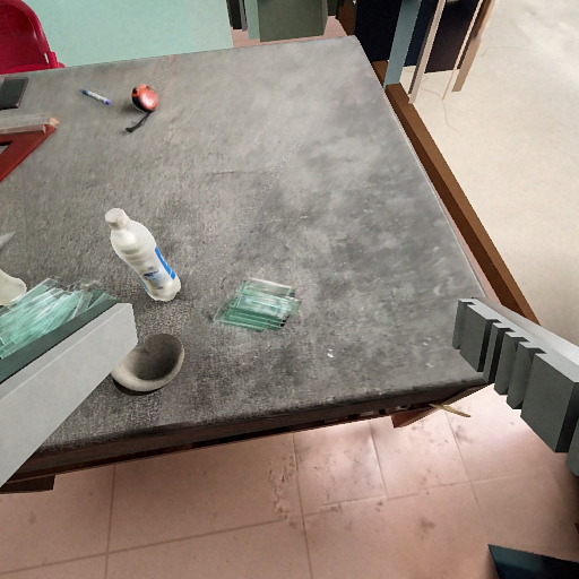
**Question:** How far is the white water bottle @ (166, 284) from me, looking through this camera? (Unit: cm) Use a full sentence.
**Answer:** The estimated depth of the white water bottle @ (166, 284) from the camera is 61.3 cm.

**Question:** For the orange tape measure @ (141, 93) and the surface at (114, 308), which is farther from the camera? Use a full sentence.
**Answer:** Of the orange tape measure @ (141, 93) and the surface at (114, 308), the more remote from the camera is the orange tape measure @ (141, 93).

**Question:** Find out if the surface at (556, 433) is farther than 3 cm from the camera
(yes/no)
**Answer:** Yes.

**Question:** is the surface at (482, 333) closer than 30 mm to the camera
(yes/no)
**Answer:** No.

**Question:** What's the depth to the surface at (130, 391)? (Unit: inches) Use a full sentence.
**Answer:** The range from the camera to the surface at (130, 391) is 22.3 in.

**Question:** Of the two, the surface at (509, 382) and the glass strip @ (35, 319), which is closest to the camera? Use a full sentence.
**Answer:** Looking at the surface at (509, 382) and the glass strip @ (35, 319), what sits nearer the lens is the surface at (509, 382).

